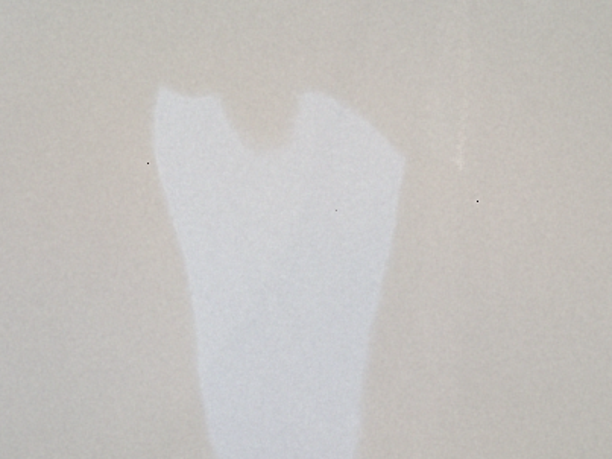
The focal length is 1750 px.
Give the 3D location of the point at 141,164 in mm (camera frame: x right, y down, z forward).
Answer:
(-21, -8, 223)

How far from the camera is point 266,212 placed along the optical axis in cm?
20.0

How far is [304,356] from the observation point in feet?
0.645

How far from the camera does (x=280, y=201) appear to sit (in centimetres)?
19.7

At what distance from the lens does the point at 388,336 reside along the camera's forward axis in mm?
180

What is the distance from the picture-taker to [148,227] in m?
0.225

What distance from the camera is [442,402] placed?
171 millimetres

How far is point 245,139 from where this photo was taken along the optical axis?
201 millimetres

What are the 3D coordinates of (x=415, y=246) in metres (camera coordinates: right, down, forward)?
(0.011, 0.002, 0.173)

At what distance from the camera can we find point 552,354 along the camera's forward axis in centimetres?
15.0

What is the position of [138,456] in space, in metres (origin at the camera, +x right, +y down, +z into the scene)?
(-0.022, 0.030, 0.233)

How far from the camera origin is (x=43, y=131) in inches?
9.62

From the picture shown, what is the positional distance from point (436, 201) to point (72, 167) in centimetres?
8.4

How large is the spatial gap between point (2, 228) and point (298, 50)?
0.283ft
